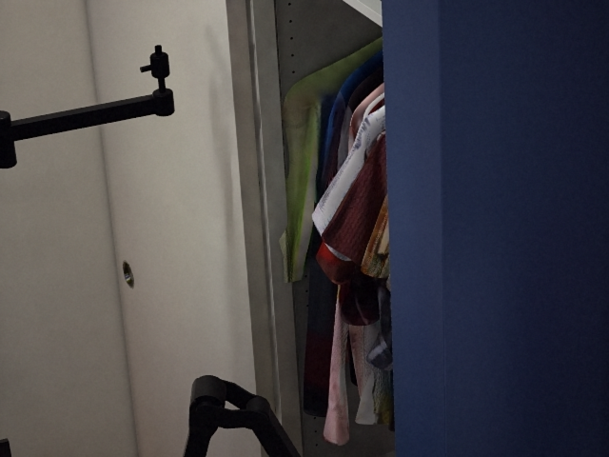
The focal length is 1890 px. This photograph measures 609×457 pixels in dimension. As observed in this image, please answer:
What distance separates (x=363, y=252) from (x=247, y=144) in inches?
11.69

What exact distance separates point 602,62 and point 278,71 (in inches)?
35.31

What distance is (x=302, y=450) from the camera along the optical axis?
3670mm

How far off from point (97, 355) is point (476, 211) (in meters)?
1.914

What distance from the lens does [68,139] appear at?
3995mm

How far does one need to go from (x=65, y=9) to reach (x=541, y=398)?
1.578m

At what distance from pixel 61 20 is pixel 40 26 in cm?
4.6

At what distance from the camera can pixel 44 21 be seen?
12.641 feet

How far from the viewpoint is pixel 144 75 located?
12.037 feet

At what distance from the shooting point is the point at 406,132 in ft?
8.235

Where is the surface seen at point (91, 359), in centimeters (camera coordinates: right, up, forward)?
(-48.0, -29.5, 425.9)

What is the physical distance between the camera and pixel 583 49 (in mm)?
2473

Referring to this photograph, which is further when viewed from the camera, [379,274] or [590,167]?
[379,274]

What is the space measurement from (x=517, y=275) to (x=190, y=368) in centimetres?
142.8

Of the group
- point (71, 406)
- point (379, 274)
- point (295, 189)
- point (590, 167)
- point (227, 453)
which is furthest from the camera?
point (71, 406)

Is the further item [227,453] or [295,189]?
[227,453]

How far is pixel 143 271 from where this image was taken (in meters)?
4.017

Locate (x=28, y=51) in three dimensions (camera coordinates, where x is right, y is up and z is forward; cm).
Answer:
(-56.6, 36.2, 386.5)

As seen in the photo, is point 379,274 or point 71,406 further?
point 71,406

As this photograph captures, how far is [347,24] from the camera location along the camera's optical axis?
3.316 metres

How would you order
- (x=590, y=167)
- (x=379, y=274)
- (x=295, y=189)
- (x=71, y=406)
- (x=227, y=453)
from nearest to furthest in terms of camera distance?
(x=590, y=167) < (x=379, y=274) < (x=295, y=189) < (x=227, y=453) < (x=71, y=406)

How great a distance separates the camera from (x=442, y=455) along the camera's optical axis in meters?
2.685

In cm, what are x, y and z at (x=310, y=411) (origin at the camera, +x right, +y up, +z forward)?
(1.2, -34.3, 352.9)
